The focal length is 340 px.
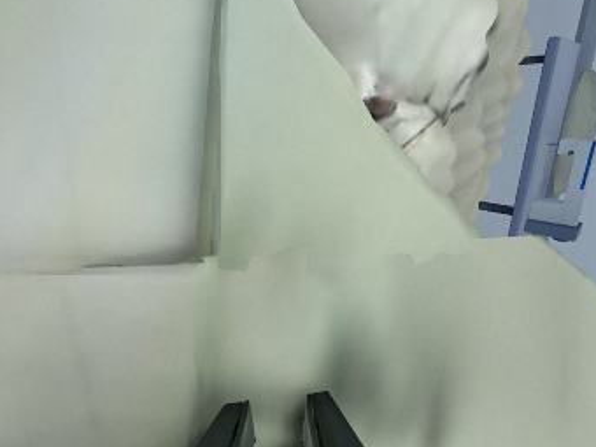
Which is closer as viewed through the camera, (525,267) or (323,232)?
(323,232)

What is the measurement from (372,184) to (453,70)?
0.589m

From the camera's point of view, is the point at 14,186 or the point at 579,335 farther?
the point at 579,335

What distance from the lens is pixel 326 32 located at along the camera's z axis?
19.70 inches

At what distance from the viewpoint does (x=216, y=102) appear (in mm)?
82

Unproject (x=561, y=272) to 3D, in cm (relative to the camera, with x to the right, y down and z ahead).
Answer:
(9.2, 1.7, 12.7)

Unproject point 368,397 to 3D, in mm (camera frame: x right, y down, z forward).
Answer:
(17, 43, 87)

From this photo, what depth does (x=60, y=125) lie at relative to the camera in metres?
0.068

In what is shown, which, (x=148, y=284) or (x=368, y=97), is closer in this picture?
(x=148, y=284)

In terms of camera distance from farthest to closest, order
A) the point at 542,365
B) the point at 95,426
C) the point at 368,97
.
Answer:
the point at 368,97, the point at 542,365, the point at 95,426

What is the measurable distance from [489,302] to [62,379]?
113mm

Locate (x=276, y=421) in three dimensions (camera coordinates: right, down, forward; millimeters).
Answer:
(-5, 46, 79)

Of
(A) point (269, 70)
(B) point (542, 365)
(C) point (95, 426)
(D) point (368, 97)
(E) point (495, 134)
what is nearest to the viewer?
(C) point (95, 426)

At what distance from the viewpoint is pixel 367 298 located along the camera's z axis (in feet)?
0.290

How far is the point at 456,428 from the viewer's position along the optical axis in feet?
0.313

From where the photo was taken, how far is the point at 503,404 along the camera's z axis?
0.335ft

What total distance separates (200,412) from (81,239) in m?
0.045

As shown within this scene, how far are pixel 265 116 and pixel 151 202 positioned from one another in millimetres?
33

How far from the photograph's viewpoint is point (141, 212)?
0.076 m

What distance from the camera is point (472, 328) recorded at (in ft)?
0.338

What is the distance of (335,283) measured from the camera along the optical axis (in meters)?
0.086

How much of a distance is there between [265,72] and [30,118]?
50 mm
